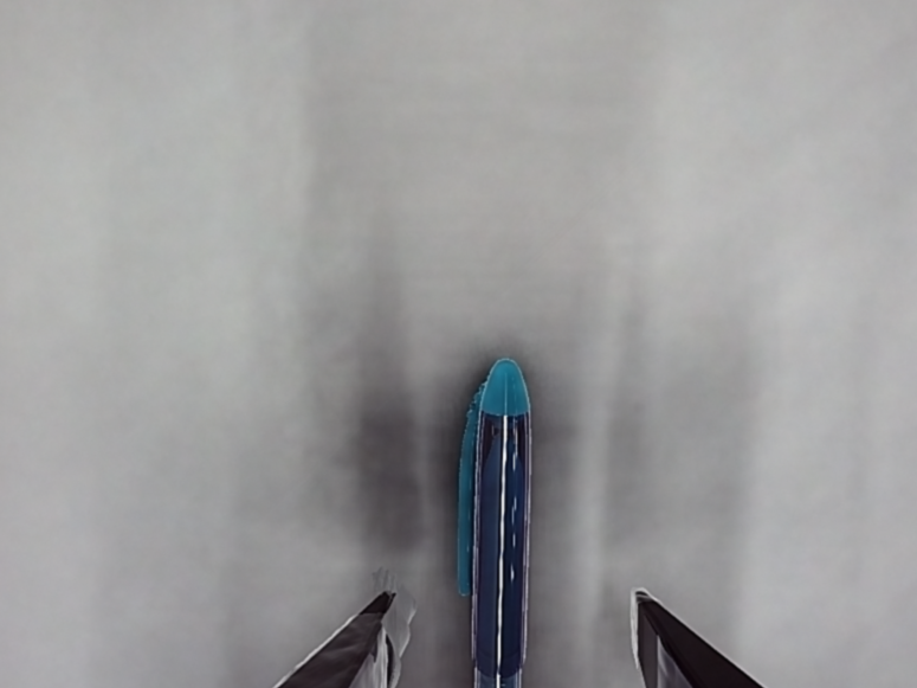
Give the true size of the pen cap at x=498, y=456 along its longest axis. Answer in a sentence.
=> At its longest, the pen cap at x=498, y=456 measures roughly 6.6 cm.
